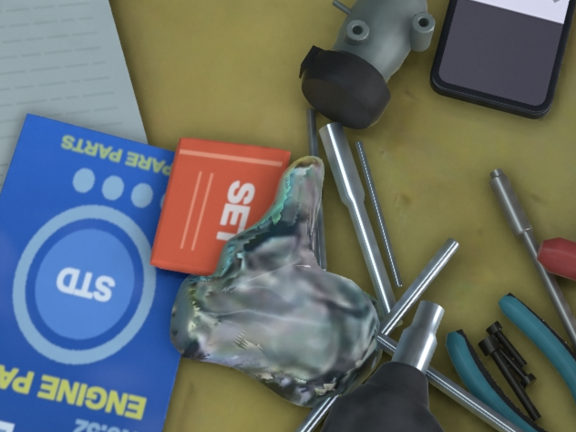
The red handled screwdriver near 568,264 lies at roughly 113.8 cm from the camera.
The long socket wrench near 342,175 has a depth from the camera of 116.5 cm.
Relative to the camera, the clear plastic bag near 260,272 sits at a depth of 111.6 cm.
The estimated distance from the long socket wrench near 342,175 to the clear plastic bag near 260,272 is 9.0 cm.
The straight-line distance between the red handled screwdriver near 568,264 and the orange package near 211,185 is 21.6 cm.
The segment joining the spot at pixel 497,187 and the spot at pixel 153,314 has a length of 22.2 cm.
